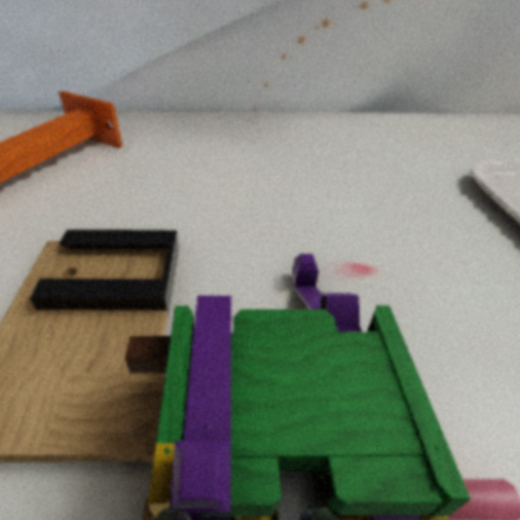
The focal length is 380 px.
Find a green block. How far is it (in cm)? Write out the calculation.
Pixel: (283, 405)
Endpoints: (336, 329), (336, 513)
Span in the image = 513 - 329 = 184 px
Actual span ≈ 5.8 cm
Distance from the camera = focal length × actual span / span in the image = 380 × 5.8 / 184 = 12.0 cm
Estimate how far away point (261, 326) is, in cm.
14.4
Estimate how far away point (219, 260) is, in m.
0.268
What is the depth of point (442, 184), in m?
0.350
